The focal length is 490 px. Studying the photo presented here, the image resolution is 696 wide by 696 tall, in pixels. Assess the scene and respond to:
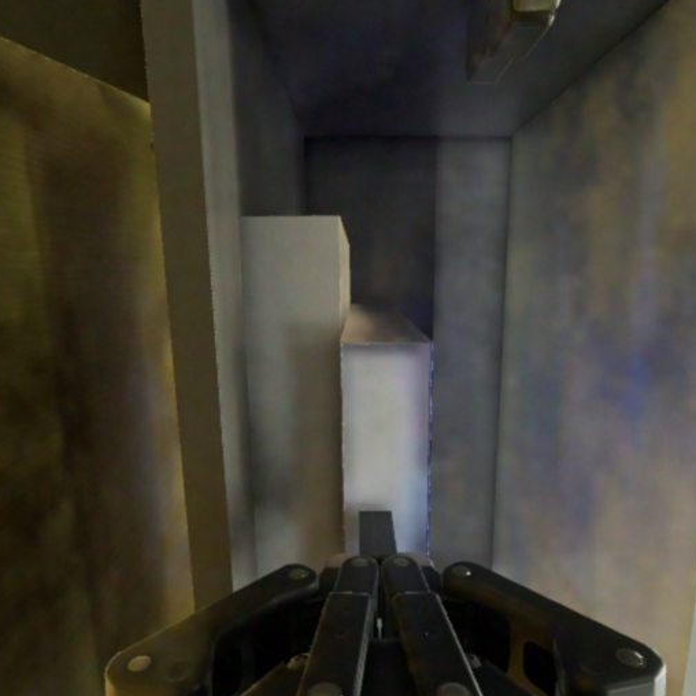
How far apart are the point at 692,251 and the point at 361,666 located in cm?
20.6

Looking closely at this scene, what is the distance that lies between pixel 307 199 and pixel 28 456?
304 mm

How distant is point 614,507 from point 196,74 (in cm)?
28.1

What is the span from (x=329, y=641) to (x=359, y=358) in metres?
0.100

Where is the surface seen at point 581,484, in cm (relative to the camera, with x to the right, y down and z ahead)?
(15.0, 8.7, 30.2)

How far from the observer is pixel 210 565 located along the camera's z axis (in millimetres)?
181

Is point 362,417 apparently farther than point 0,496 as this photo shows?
No

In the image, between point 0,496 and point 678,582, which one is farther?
point 0,496

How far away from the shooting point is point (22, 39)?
18.3 centimetres

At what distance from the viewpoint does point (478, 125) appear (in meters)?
0.411

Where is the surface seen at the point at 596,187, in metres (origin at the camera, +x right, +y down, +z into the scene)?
(0.147, -0.095, 0.287)

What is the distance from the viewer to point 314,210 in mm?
455

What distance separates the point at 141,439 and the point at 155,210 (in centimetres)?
19.7

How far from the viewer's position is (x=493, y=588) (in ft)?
0.431

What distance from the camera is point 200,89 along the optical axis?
0.157m

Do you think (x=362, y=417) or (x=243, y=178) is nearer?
(x=362, y=417)

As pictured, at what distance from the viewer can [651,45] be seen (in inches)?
9.23

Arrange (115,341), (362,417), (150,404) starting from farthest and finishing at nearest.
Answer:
(150,404) > (115,341) > (362,417)

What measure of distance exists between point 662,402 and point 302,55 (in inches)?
10.28

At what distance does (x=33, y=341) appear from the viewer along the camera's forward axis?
269 mm

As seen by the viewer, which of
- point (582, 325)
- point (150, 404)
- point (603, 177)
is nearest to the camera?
point (603, 177)

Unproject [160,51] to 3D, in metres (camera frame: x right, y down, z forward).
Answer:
(-0.056, -0.090, 0.154)

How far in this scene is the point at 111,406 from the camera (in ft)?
1.143
